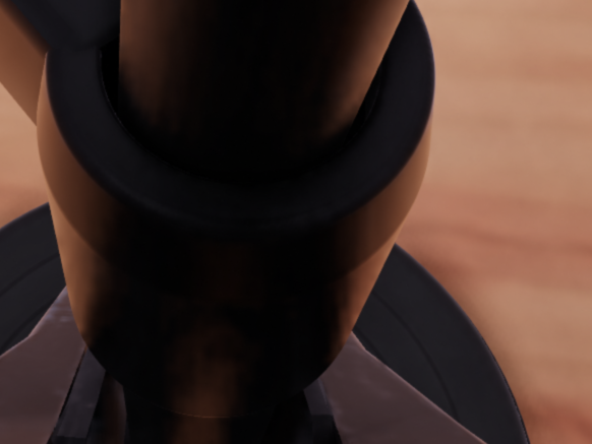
Looking through the camera, the spot at (560, 140) is about 225 millimeters away.
Looking through the camera, the spot at (334, 349) is about 75 millimeters away.
Looking through the camera, the spot at (108, 291) is about 60 millimeters away.
